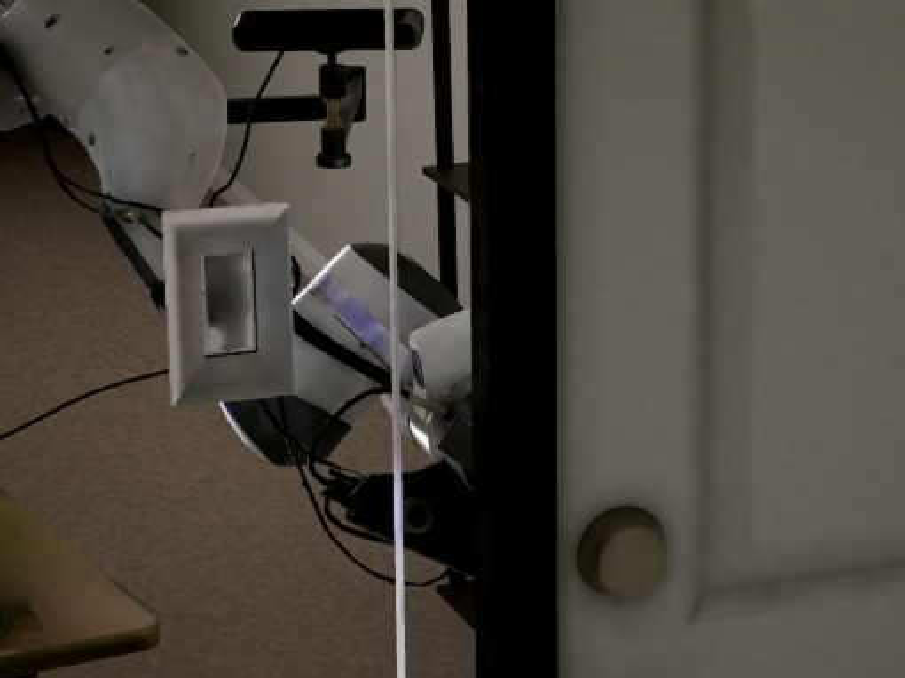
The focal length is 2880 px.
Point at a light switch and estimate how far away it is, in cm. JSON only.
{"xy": [215, 364], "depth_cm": 179.1}
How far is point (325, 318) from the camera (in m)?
2.100
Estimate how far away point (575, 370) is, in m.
1.832
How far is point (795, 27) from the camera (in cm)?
182.5
